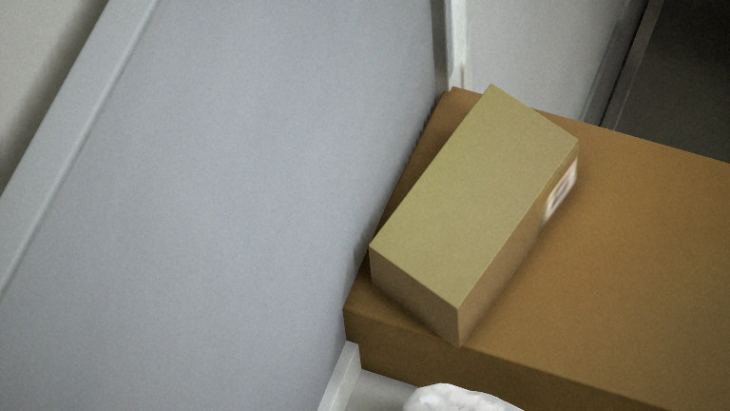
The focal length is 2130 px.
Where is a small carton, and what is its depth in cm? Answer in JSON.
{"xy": [503, 148], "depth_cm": 138.0}
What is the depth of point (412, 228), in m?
1.35
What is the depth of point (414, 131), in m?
1.45
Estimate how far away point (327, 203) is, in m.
1.28
